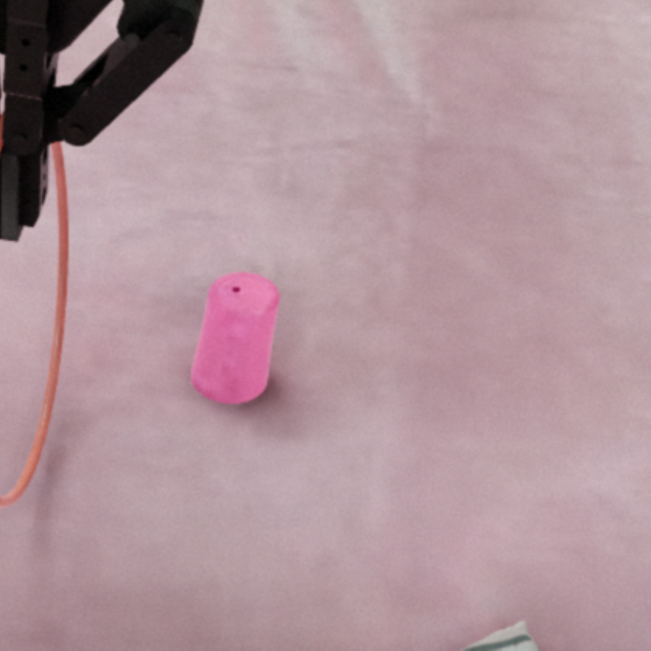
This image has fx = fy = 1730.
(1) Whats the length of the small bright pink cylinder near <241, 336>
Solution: About 5.3 centimeters.
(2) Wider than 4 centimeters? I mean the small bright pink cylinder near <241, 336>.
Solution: No.
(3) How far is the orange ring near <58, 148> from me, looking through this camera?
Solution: About 64.5 centimeters.
